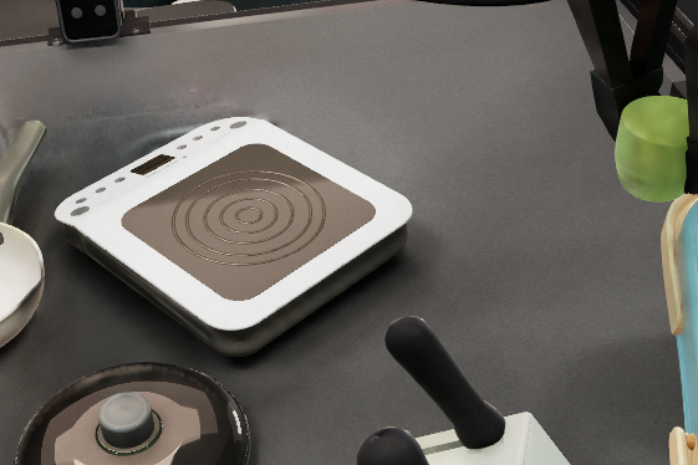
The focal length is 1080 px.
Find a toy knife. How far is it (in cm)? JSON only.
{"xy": [469, 428], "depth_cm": 36.5}
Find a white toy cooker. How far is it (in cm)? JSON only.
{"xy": [307, 225], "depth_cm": 61.3}
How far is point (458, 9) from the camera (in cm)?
87.4
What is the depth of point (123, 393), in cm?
52.4
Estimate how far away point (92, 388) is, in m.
0.55
